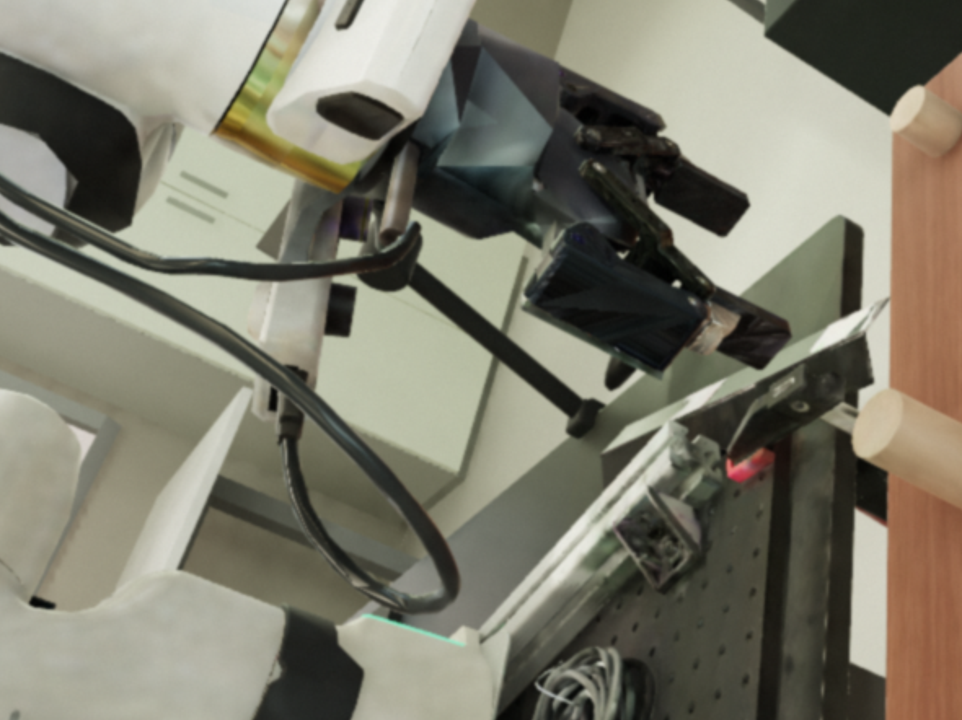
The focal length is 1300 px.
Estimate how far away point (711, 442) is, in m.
0.829
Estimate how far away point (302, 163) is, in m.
0.434
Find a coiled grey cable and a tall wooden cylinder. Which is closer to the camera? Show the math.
Coiled grey cable: pixel (608, 689), depth ≈ 74.4 cm
Tall wooden cylinder: pixel (938, 437), depth ≈ 52.2 cm
Comparison: 52.2 < 74.4
Closer: tall wooden cylinder
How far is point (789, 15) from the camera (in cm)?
204.2
